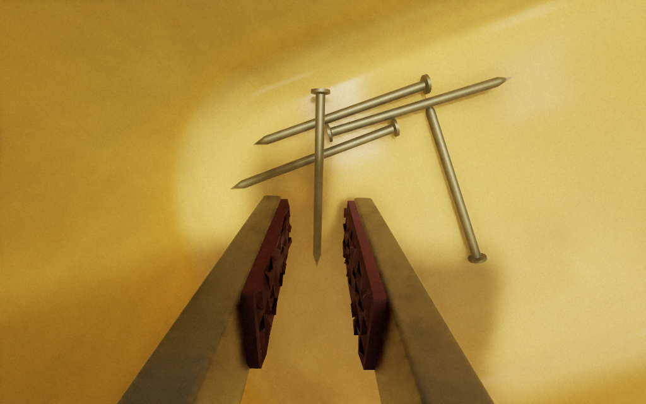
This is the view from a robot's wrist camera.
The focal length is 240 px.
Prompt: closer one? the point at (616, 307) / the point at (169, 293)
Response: The point at (169, 293).

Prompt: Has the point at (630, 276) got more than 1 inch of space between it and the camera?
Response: Yes.

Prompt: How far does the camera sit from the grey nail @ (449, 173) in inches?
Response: About 3.2 inches.

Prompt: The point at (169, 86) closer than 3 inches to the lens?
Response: Yes.

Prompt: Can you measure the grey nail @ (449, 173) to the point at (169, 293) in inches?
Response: About 3.7 inches.

